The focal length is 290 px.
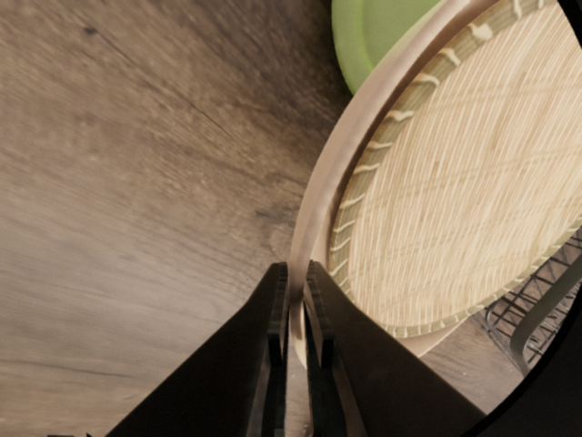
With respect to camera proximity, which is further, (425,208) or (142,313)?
(142,313)

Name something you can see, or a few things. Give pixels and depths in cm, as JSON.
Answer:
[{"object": "grey wire dish rack", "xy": [540, 309], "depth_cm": 23.1}]

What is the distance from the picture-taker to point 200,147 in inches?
7.48

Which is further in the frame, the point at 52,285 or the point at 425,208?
the point at 52,285

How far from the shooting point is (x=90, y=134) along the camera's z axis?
0.164 metres

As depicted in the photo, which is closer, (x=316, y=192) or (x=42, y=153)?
(x=316, y=192)

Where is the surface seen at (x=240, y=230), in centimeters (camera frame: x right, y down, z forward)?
(-3.8, 0.9, 22.3)

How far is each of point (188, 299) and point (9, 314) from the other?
0.104 meters

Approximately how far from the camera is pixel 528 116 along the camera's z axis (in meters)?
0.123

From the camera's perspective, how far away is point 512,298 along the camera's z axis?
44.7cm

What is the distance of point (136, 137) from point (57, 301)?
117mm

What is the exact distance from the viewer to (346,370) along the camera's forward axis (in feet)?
0.158

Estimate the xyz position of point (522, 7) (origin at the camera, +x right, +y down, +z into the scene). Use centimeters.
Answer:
(6.8, -6.2, 8.7)

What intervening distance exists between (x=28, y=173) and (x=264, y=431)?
17.7cm

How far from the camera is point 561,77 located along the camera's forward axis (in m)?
0.117

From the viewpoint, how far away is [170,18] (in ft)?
0.526

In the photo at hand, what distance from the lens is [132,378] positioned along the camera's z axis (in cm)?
23.0

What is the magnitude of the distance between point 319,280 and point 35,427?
0.266 meters
